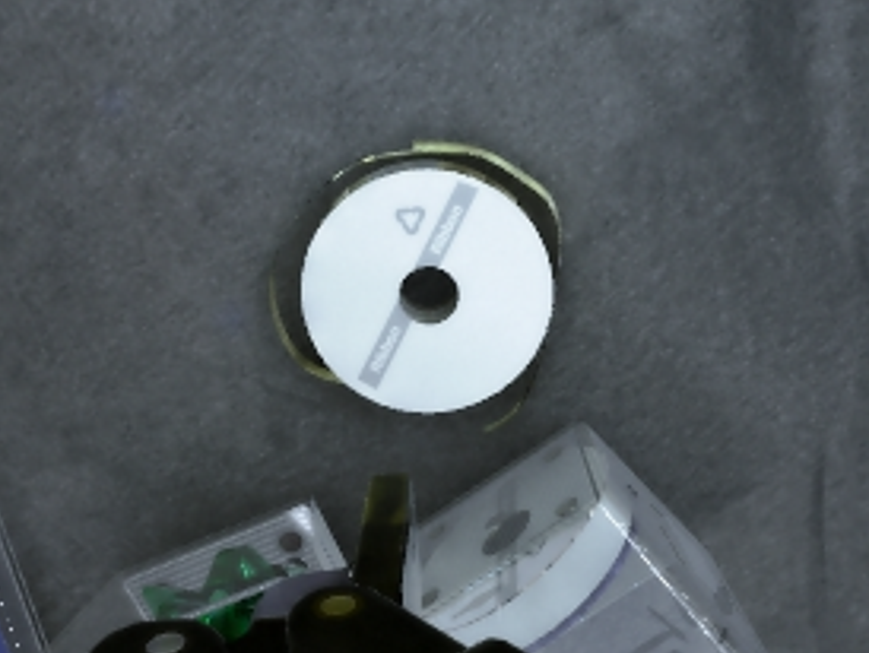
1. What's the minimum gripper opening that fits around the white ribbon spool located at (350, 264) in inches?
3.3 inches.
